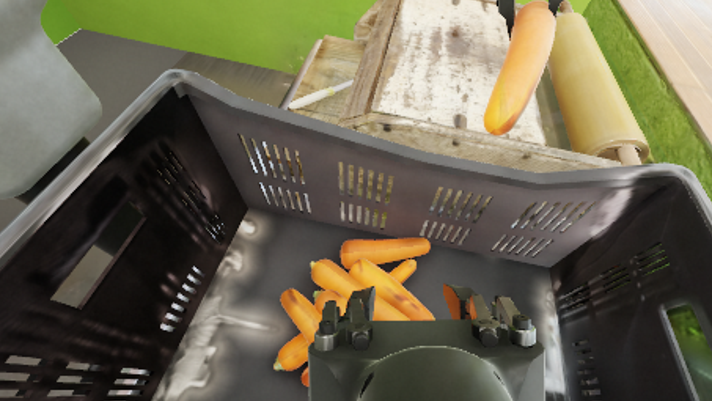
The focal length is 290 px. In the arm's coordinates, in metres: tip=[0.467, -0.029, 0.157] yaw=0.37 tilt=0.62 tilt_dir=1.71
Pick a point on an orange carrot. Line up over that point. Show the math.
Orange carrot: at (360, 266)
Going straight down, the gripper lands at: (383, 330)
Error right in the picture: about -0.033 m
Error up in the picture: about 0.085 m
Picture right, in the arm's axes = (cos(yaw), sin(yaw)) = (cos(0.37), sin(0.37)) = (0.932, 0.362)
Picture up, in the arm's axes = (-sin(yaw), cos(yaw)) = (-0.362, 0.932)
Move = error right * picture right + error up * picture up = -0.033 * (0.932, 0.362) + 0.085 * (-0.362, 0.932) = (-0.062, 0.067) m
New position = tip + move = (0.467, -0.029) + (-0.062, 0.067) = (0.405, 0.038) m
Distance to move = sqrt((-0.062)^2 + 0.067^2) = 0.091 m
Lined up before moving (within 0.02 m)? 0.091 >= 0.02, so no
